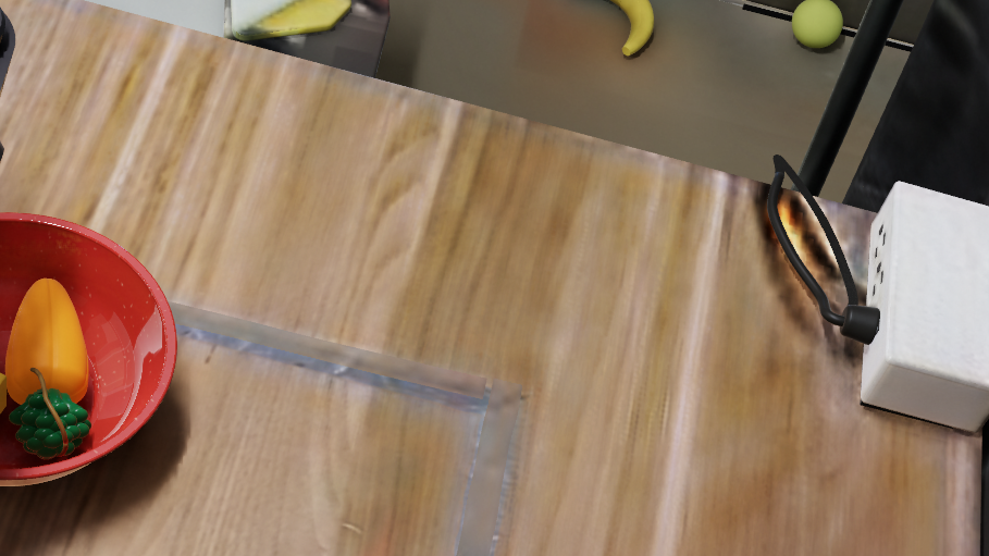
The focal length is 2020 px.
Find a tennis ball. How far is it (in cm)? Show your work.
Location: (826, 21)
Endpoints: (792, 22), (842, 22)
Size in the image = 842 − 792 = 50 px
True size ≈ 6.5 cm
Depth = focal length × true size ÷ size in the image = 2020 × 6.5 ÷ 50 = 262.6 cm
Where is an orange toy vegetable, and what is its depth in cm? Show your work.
Location: (50, 329)
Endpoints: (5, 370), (88, 367)
Size in the image = √((88 − 5)² + (370 − 367)²) = 83 px
True size ≈ 4.1 cm
Depth = focal length × true size ÷ size in the image = 2020 × 4.1 ÷ 83 = 99.8 cm
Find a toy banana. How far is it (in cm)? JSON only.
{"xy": [638, 17], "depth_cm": 257.6}
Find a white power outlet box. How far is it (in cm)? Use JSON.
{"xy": [955, 328], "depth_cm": 114.0}
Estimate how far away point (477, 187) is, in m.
1.200
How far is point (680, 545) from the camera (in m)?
1.069
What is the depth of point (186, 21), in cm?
201.4
